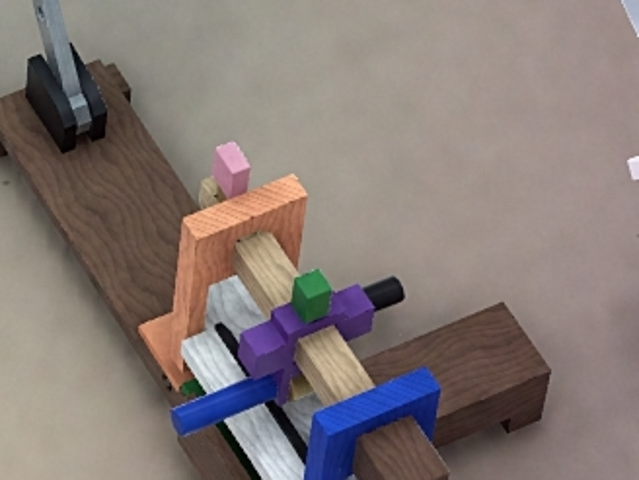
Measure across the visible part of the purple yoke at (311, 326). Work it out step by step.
Physical size ≈ 7.7 cm
Edge pixels: (251, 378), (360, 286)
Size in pixels = √((360 − 251)² + (378 − 286)²) = 143 px
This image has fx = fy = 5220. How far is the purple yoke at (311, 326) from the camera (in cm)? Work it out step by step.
Depth = focal length × physical size / size in pixels = 5220 × 7.7 / 143 = 281.1 cm
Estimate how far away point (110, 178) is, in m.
2.98
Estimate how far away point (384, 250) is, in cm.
298.6
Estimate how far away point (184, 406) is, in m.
2.78
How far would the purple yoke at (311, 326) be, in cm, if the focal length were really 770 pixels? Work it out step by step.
Depth = focal length × physical size / size in pixels = 770 × 7.7 / 143 = 41.5 cm
